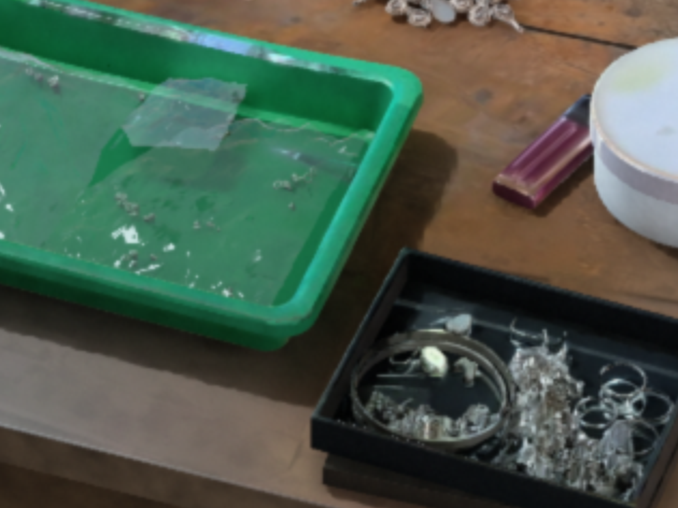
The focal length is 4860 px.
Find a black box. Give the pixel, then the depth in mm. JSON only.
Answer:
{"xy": [672, 347], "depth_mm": 2107}

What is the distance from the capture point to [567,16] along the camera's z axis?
2.295 meters

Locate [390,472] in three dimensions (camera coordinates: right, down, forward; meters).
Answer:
(0.022, 0.092, 2.052)

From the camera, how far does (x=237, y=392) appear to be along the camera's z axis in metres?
2.103

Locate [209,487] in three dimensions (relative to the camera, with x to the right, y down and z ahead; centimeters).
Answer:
(-5.5, 9.9, 207.0)

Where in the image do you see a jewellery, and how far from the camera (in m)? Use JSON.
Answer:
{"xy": [545, 382], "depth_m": 2.083}

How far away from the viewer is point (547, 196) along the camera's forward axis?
220.0 cm

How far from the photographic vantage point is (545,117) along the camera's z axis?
2240 millimetres

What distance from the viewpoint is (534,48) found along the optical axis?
2.277 meters

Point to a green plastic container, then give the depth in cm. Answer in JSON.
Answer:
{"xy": [364, 110], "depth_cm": 222.0}

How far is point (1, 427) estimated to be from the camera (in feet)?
6.849

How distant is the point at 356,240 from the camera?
2.138 meters

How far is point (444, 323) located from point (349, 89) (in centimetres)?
15.3

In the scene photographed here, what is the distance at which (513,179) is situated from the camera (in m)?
2.192
